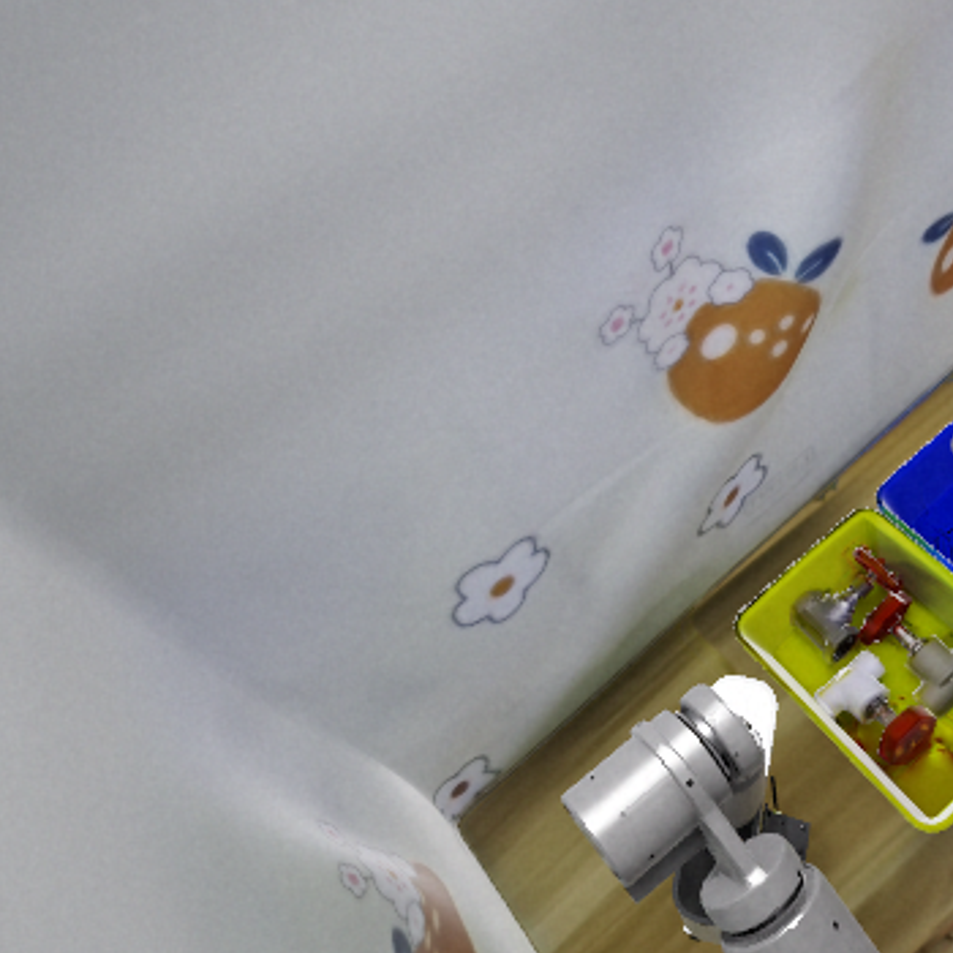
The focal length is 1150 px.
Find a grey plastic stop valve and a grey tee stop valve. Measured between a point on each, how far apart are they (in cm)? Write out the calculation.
Grey plastic stop valve: at (932, 692), depth ≈ 102.1 cm
Grey tee stop valve: at (829, 611), depth ≈ 108.8 cm
Gap in the image plane ≈ 9.7 cm
Depth gap = 108.8 - 102.1 = 6.7 cm
Total distance = √(gap in the image plane² + depth gap²) = √(9.7² + 6.7²) = 11.8 cm
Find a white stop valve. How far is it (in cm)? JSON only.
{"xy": [867, 698], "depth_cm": 102.8}
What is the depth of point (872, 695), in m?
1.03
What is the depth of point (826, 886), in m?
0.65
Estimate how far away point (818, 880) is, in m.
0.65
